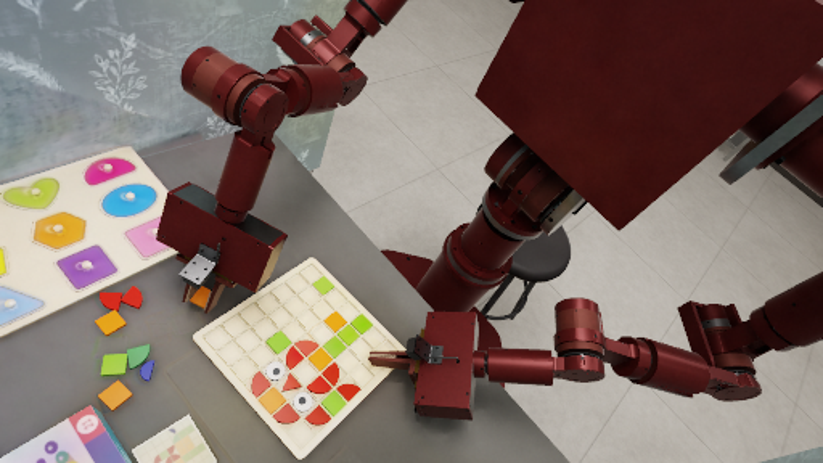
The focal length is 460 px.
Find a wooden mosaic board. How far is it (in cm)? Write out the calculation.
Location: (298, 306)
Edges: (248, 299), (355, 408)
Size in pixels = sqrt((355 - 248)**2 + (408 - 299)**2) = 153 px
Actual size ~ 22.2 cm
Distance from the camera = focal length * actual size / size in pixels = 460 * 22.2 / 153 = 66.7 cm
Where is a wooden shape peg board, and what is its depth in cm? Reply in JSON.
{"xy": [15, 229], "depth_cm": 62.4}
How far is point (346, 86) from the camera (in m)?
0.71
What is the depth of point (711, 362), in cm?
68.7
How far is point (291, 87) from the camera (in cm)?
56.9
